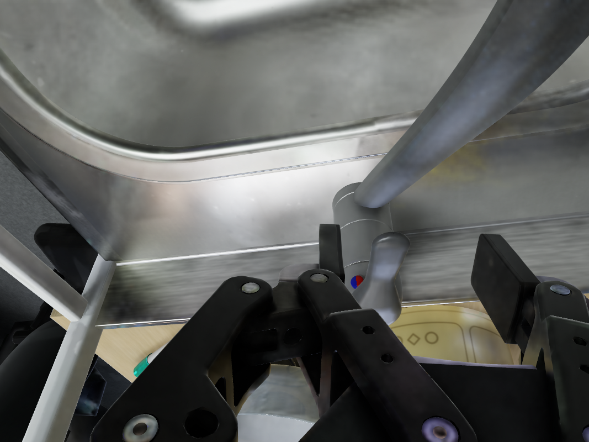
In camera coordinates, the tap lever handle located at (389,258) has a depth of 223mm.
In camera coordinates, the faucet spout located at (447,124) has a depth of 162mm.
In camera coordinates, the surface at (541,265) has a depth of 335mm.
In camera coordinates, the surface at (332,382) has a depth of 101mm.
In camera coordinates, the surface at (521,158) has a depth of 313mm.
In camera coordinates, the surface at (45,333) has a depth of 1086mm.
